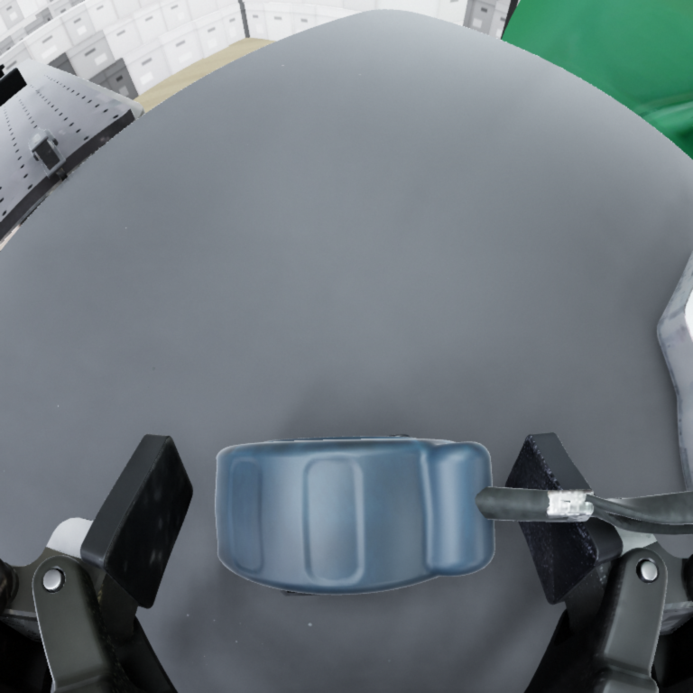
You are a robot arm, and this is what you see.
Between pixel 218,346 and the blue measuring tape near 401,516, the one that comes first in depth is the blue measuring tape near 401,516.
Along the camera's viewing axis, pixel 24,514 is 9.9 cm out.
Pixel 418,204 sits 15.3 cm from the camera.
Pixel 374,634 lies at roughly 9.0 cm from the camera.
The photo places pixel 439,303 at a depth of 13.4 cm.
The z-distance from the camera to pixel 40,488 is 10.4 cm.
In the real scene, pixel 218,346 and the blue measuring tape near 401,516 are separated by 10.0 cm, point to point.
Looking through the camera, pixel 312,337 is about 12.9 cm away.
